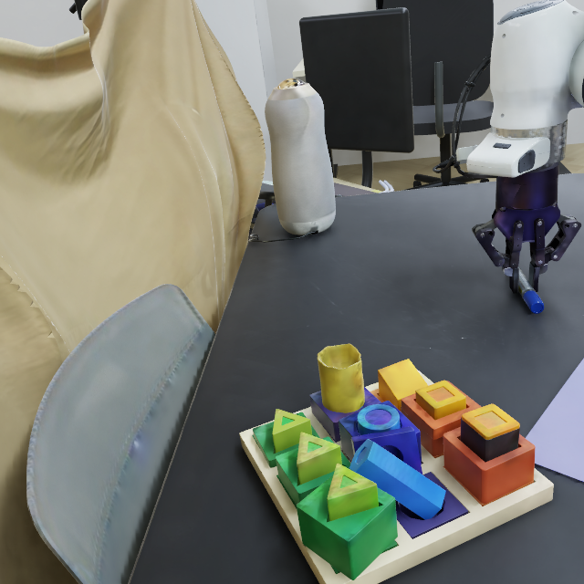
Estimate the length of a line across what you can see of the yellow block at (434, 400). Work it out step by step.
Actual size ≈ 3.8 cm
Opposite edges: (420, 406), (459, 392)
Size in pixels = sqrt((459 - 420)^2 + (406 - 392)^2) = 41 px
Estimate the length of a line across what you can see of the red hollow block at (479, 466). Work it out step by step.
Actual size ≈ 7.3 cm
Opposite edges: (444, 462), (533, 473)
Size in pixels = sqrt((533 - 444)^2 + (473 - 462)^2) = 90 px
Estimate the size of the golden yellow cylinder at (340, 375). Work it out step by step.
Actual size ≈ 6.7 cm
Opposite edges: (337, 345), (345, 413)
Size in pixels = sqrt((345 - 337)^2 + (413 - 345)^2) = 68 px
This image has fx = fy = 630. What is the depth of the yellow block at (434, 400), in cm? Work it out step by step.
Depth = focal length * actual size / size in pixels = 630 * 3.8 / 41 = 58.4 cm
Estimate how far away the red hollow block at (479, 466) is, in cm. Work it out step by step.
Depth = focal length * actual size / size in pixels = 630 * 7.3 / 90 = 51.1 cm
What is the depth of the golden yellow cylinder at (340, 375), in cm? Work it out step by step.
Depth = focal length * actual size / size in pixels = 630 * 6.7 / 68 = 62.1 cm
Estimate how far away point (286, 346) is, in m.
0.818
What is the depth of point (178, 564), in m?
0.525
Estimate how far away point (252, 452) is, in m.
0.613
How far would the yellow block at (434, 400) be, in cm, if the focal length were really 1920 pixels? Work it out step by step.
Depth = focal length * actual size / size in pixels = 1920 * 3.8 / 41 = 178.0 cm
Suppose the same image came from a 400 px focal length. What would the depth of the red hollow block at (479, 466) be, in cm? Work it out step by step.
Depth = focal length * actual size / size in pixels = 400 * 7.3 / 90 = 32.4 cm
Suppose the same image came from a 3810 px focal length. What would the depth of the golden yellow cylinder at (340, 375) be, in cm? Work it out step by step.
Depth = focal length * actual size / size in pixels = 3810 * 6.7 / 68 = 375.4 cm
